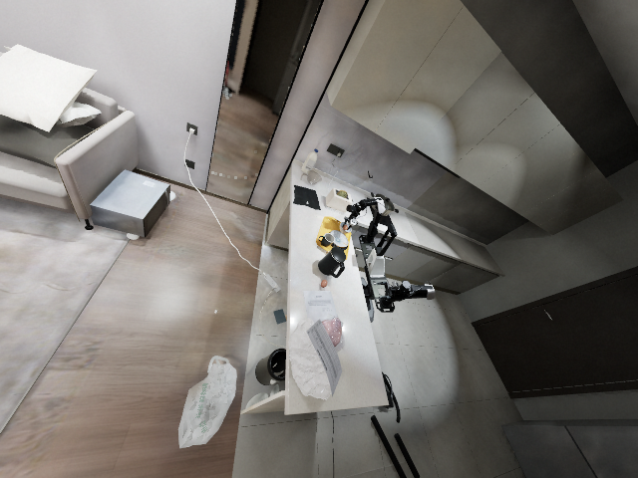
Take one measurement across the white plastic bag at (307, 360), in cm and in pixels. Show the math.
Actual span ~ 14.0 cm
Edges: (292, 365), (319, 358)
Apparent span = sqrt((319 - 292)**2 + (365 - 358)**2) = 28 px
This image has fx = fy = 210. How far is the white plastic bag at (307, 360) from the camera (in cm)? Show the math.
Distance from the camera = focal length * actual span / apparent span = 210 * 14.0 / 28 = 105.0 cm
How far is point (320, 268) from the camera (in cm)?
146.9
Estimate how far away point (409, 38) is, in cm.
126.0
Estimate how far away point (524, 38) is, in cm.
157.5
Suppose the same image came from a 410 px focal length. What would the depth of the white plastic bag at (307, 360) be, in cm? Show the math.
Distance from the camera = focal length * actual span / apparent span = 410 * 14.0 / 28 = 205.0 cm
